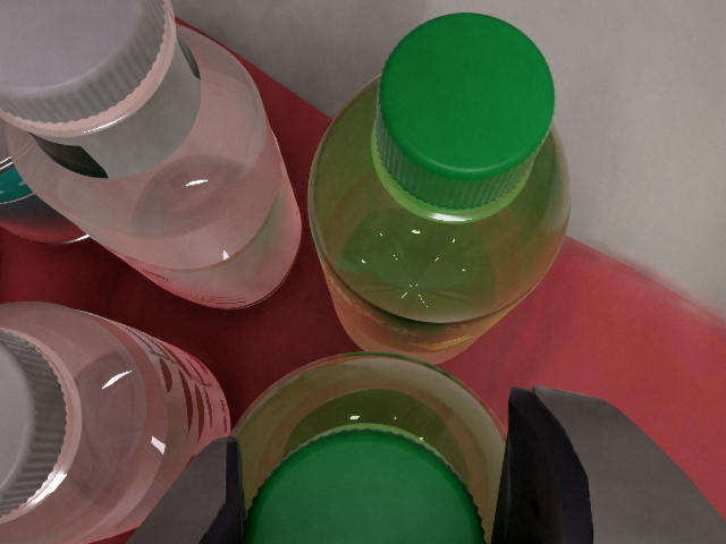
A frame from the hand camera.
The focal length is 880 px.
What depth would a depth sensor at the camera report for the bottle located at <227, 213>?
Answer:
Around 227 millimeters
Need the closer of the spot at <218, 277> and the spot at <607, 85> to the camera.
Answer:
The spot at <218, 277>
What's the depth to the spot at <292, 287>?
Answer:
Around 355 millimeters
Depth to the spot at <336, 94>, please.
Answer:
Around 370 millimeters
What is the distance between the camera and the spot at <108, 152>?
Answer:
Around 190 millimeters
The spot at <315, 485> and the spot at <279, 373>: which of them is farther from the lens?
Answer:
The spot at <279, 373>
